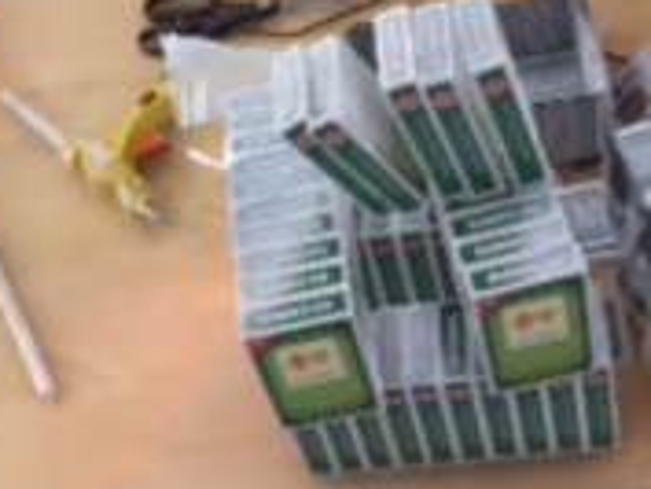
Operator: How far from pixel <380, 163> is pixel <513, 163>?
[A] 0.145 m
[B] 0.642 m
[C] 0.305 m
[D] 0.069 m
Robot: D
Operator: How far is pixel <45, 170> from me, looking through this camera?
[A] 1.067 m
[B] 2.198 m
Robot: A
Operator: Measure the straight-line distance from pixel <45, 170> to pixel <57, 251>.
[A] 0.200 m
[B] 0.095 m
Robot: B
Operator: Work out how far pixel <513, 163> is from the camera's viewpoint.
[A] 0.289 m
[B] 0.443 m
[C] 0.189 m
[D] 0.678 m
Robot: D
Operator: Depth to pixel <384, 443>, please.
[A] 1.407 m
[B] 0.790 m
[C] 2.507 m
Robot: B
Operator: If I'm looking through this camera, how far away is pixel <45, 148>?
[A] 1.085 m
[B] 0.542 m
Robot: A
